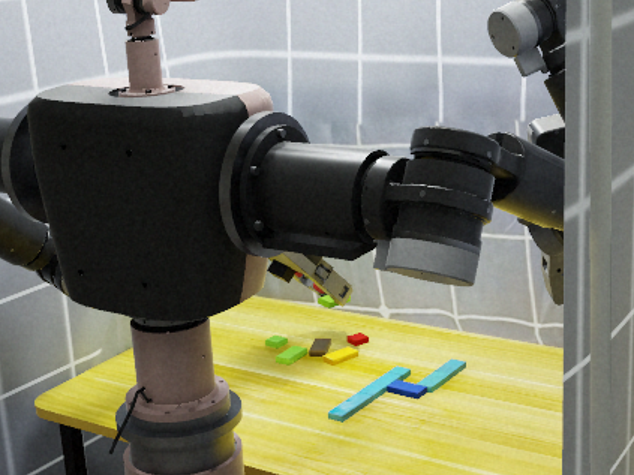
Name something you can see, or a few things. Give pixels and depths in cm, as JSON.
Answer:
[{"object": "long green block", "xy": [299, 351], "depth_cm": 201.4}, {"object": "long light blue block", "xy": [352, 402], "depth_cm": 180.1}, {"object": "dark blue flat block", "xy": [417, 390], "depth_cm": 183.0}, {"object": "yellow block", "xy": [340, 358], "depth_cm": 197.9}]

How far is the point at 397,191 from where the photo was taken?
1165mm

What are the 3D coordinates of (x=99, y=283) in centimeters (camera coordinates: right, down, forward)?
(-26.1, 5.6, 136.7)

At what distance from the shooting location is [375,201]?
117.1 centimetres

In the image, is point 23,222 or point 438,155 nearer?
point 438,155

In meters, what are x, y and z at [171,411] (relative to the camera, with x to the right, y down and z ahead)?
(-0.182, 0.218, 1.426)

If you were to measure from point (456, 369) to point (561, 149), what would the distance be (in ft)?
1.923

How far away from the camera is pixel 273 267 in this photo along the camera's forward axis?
6.399 ft

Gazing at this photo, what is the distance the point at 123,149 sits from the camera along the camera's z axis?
1280 millimetres

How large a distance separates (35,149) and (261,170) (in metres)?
0.310

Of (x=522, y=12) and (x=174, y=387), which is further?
(x=174, y=387)

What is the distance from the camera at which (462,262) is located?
1.135 m

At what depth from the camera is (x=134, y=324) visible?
1.446 metres

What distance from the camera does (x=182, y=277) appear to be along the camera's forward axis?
130.4cm

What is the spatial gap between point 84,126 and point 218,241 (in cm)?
20.3

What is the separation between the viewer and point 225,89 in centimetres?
134.0

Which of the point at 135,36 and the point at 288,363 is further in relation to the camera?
the point at 288,363

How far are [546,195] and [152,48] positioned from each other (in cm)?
48.8
